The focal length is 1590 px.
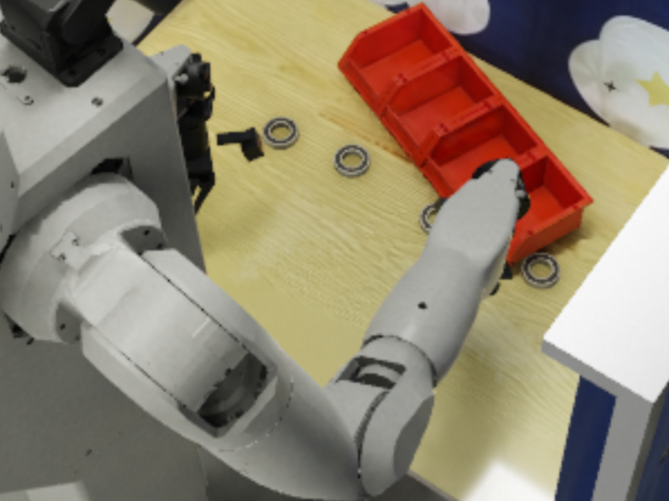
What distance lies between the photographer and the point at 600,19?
87.86 inches

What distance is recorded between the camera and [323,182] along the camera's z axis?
7.742ft

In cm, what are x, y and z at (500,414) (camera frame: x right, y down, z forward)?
(22.3, 22.1, 214.8)

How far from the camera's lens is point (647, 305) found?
1.084 meters

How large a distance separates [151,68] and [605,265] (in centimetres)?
44.0

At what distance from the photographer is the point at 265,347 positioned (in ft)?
4.433

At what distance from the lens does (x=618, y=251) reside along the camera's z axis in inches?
43.60

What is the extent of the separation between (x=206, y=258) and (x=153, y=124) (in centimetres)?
94.8

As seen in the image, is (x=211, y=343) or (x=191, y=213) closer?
(x=211, y=343)

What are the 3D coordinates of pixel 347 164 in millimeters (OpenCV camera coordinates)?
(20, -129, 2375)

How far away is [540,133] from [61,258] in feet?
4.034

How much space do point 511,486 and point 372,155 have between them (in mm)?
565

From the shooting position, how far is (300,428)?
145.5cm

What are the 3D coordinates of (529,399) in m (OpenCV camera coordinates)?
(0.264, 0.202, 2.159)

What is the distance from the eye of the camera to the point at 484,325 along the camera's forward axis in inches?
87.46

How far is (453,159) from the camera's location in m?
2.368

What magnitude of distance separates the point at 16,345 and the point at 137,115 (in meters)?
0.242

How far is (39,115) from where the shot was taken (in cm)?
130.4

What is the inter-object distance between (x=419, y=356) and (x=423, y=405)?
62 mm
